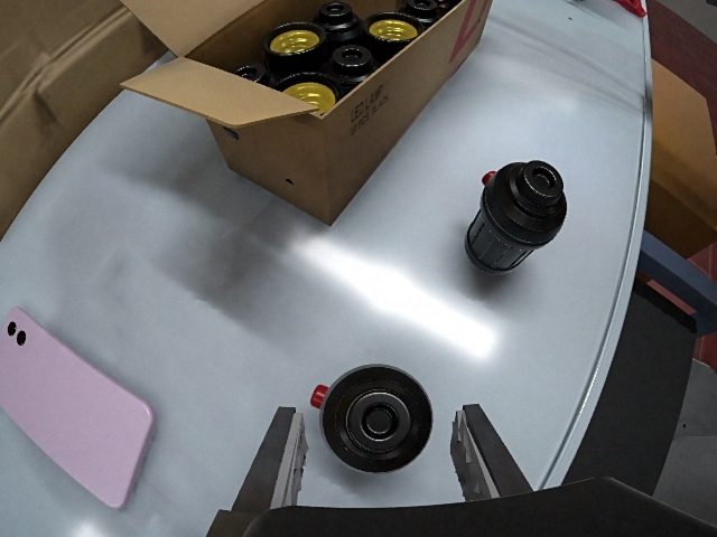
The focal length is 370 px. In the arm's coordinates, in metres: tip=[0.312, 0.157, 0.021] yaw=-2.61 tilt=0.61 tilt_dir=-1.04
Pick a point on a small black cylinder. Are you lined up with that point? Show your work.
Small black cylinder: pixel (375, 439)
Spot straight below the gripper: (376, 431)
Error right in the picture ≈ 0.000 m
Error up in the picture ≈ -0.002 m
Picture right, in the arm's axes = (cos(yaw), sin(yaw)) = (cos(-2.61), sin(-2.61)) = (-0.862, -0.507)
Picture up, in the arm's axes = (-sin(yaw), cos(yaw)) = (0.507, -0.862)
Move = error right × picture right + error up × picture up = 0.000 × (-0.862, -0.507) + (-0.002) × (0.507, -0.862) = (-0.001, 0.002) m
Goal = tip + move = (0.312, 0.157) + (-0.001, 0.002) = (0.311, 0.159) m
Length of the move = √((-0.001)² + 0.002²) = 0.002 m
Lined up (within 0.02 m)? 0.002 < 0.02, so yes
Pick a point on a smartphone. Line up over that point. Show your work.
Smartphone: pixel (80, 441)
Spot straight below the gripper: (376, 431)
Error right in the picture ≈ -0.155 m
Error up in the picture ≈ -0.026 m
Picture right, in the arm's axes = (cos(yaw), sin(yaw)) = (cos(-2.61), sin(-2.61)) = (-0.862, -0.507)
Picture up, in the arm's axes = (-sin(yaw), cos(yaw)) = (0.507, -0.862)
Move = error right × picture right + error up × picture up = -0.155 × (-0.862, -0.507) + (-0.026) × (0.507, -0.862) = (0.120, 0.101) m
Goal = tip + move = (0.312, 0.157) + (0.120, 0.101) = (0.432, 0.258) m
Length of the move = √(0.120² + 0.101²) = 0.157 m
Already lined up (within 0.02 m)? 0.157 ≥ 0.02, so no
